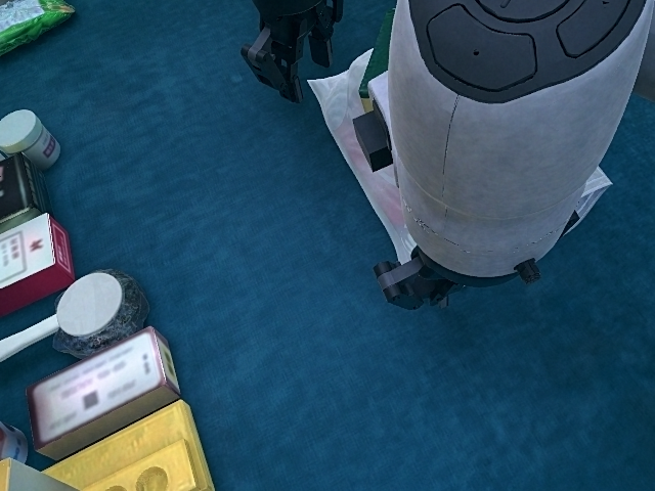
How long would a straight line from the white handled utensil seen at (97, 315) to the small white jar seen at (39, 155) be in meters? About 0.251 m apart.
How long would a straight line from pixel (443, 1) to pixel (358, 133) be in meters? About 0.186 m apart.
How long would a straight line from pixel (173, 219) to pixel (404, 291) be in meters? About 0.313 m apart.
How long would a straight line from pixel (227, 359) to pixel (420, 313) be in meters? About 0.167 m apart.
